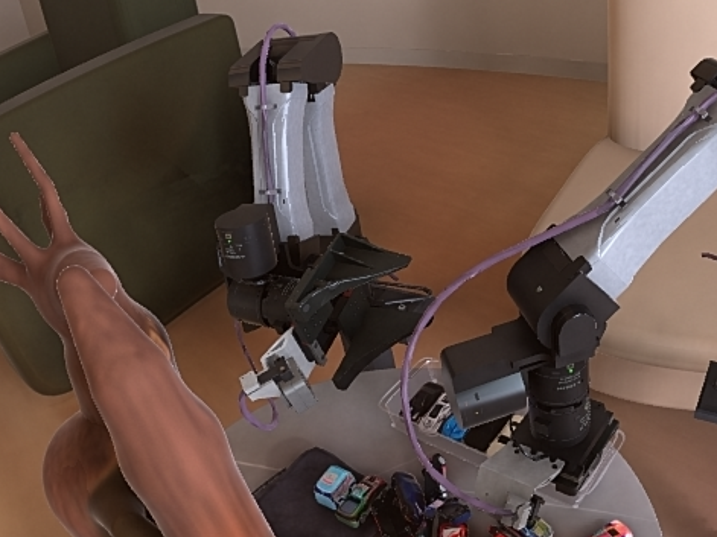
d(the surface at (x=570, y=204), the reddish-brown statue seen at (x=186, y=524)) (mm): 1229
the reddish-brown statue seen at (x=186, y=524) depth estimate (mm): 311
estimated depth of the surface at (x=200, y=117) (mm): 1632
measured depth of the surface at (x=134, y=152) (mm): 1544
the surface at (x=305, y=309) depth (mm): 666
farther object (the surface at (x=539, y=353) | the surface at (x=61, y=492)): surface at (x=539, y=353)
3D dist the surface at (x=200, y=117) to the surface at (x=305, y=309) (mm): 1091
